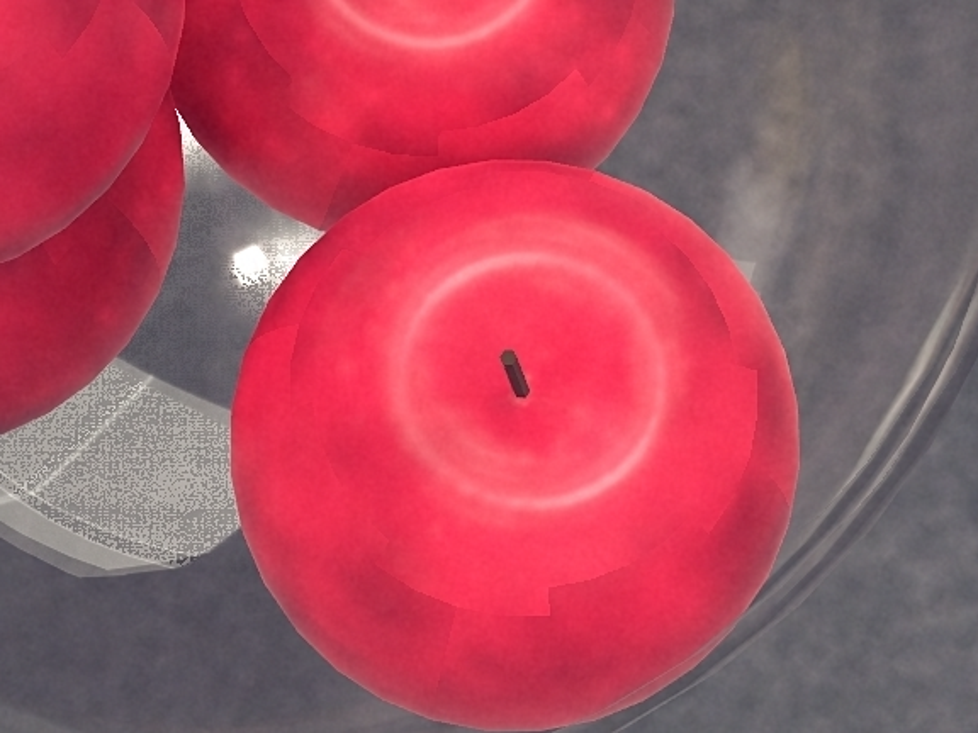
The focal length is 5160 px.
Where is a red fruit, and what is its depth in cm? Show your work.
Pixel: (528, 386)
Endpoints: (268, 589), (755, 290)
Size in the image = √((755 − 268)² + (589 − 290)²) = 571 px
Real size ≈ 6.7 cm
Distance from the camera = focal length × real size ÷ size in the image = 5160 × 6.7 ÷ 571 = 60.5 cm
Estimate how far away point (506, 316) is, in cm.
59.5
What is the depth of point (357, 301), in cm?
59.4
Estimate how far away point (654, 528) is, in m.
0.59
